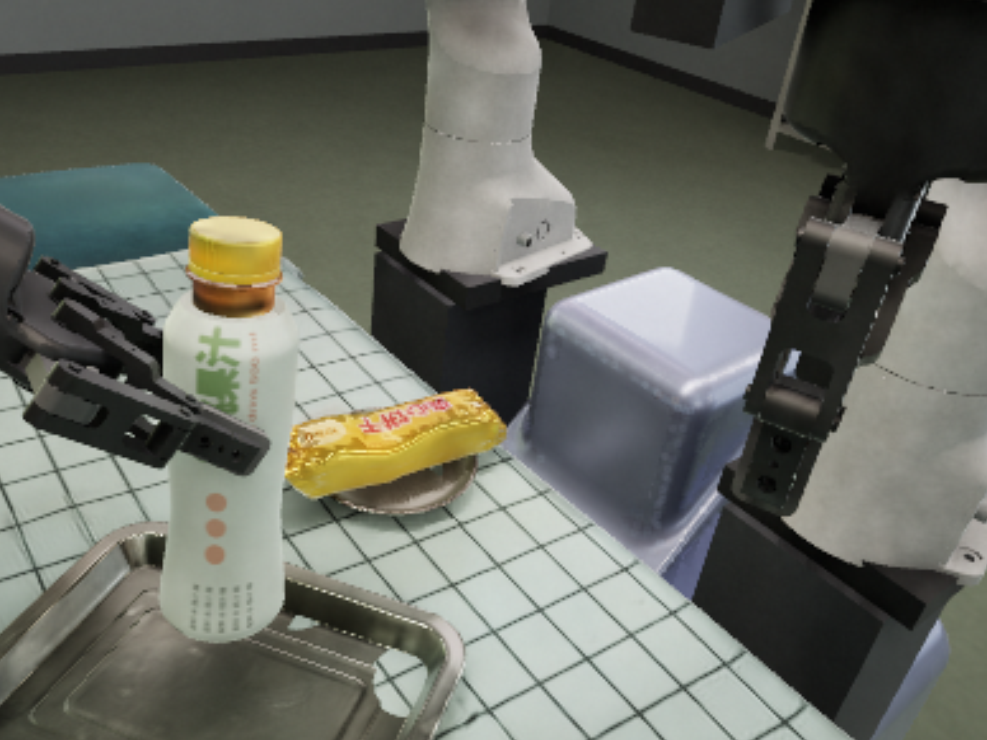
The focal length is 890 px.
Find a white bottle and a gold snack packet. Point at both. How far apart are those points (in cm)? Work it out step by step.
White bottle: at (220, 514), depth ≈ 42.0 cm
Gold snack packet: at (390, 453), depth ≈ 61.2 cm
Difference in the image plane ≈ 6.0 cm
Depth difference = 61.2 - 42.0 = 19.2 cm
Straight-line distance = √(difference in the image plane² + depth difference²) = √(6.0² + 19.2²) = 20.1 cm
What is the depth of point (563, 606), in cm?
58.1
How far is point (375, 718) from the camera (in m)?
0.494
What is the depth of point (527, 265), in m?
0.952
